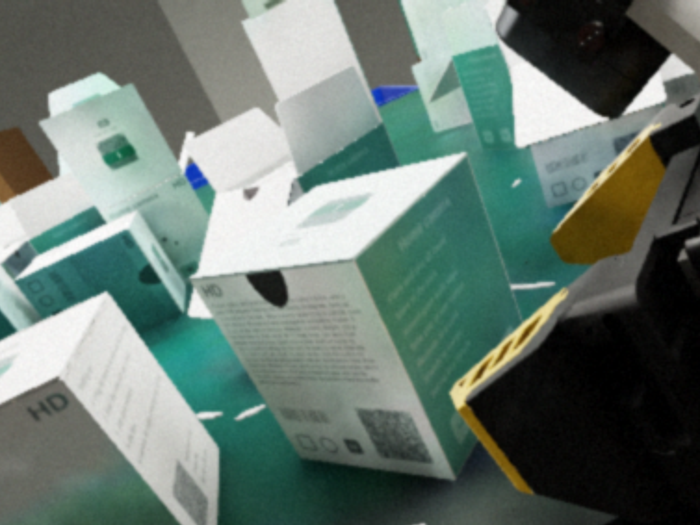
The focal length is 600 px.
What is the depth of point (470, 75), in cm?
58.3
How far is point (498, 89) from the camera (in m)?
0.56
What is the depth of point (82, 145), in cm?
54.1
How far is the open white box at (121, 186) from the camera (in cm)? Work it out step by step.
True span ≈ 8.7 cm
Edge pixels: (94, 205), (172, 152)
Span in pixels = √((172 - 94)² + (205 - 152)²) = 94 px
Distance = focal length · true span / span in pixels = 600 · 8.7 / 94 = 55.5 cm
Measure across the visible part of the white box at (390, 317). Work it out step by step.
True span ≈ 13.4 cm
Edge pixels: (312, 191), (472, 448)
Span in pixels = √((472 - 312)² + (448 - 191)²) = 303 px
